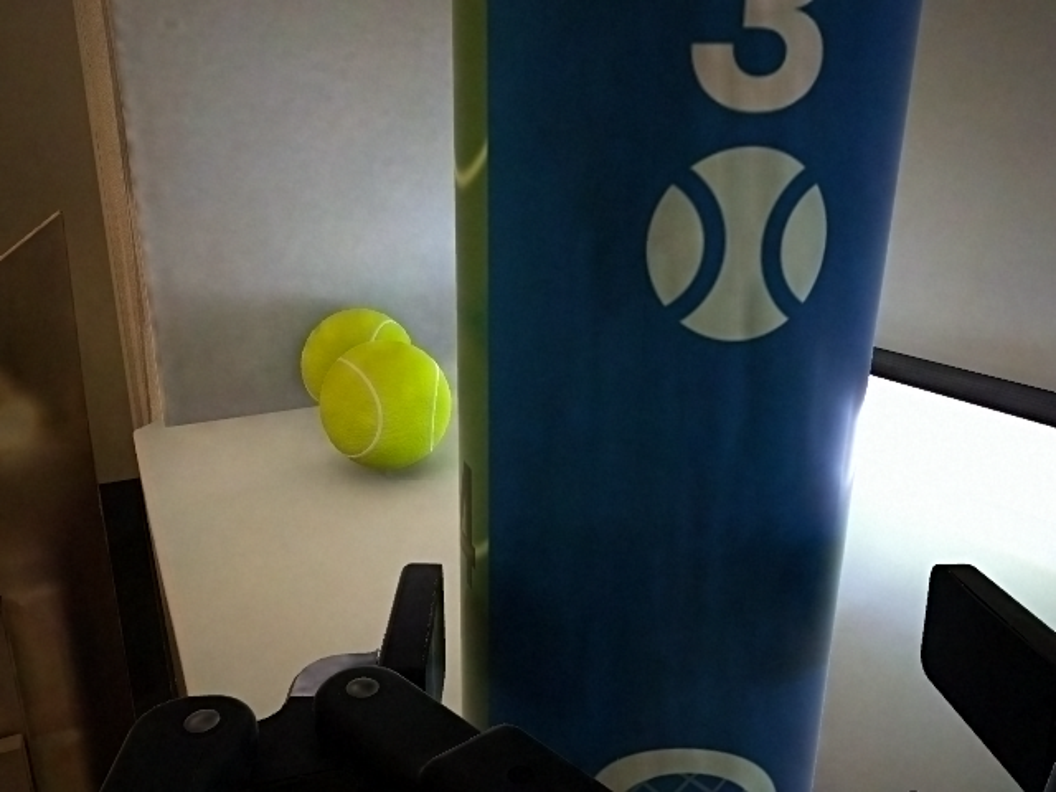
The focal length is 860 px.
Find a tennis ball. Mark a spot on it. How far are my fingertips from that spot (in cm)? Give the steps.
Where the fingertips would meet: at (672, 583), depth ≈ 16.9 cm
Tennis ball: at (365, 388), depth ≈ 39.5 cm
Ahead = object depth - fingertip depth = 39.5 - 16.9 = 22.6 cm
Right of the fingertips ≈ -10.3 cm
Down from the fingertips ≈ -4.0 cm
Total distance = √(ahead² + right² + down²) = √(22.6² + (-10.3)² + (-4.0)²) = 25.2 cm
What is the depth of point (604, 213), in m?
0.12
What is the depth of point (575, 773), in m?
0.09
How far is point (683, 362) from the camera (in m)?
0.12
